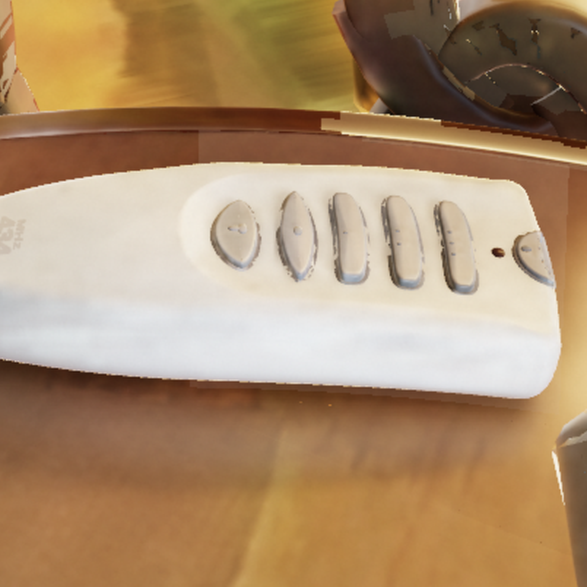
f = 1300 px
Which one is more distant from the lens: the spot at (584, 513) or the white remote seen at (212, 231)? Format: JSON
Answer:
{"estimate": "white remote seen at (212, 231)"}
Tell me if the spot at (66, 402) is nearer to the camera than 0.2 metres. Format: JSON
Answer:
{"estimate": false}
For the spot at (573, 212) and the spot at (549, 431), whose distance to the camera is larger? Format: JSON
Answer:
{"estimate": "spot at (573, 212)"}
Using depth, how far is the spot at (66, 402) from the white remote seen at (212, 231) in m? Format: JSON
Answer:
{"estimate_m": 0.046}
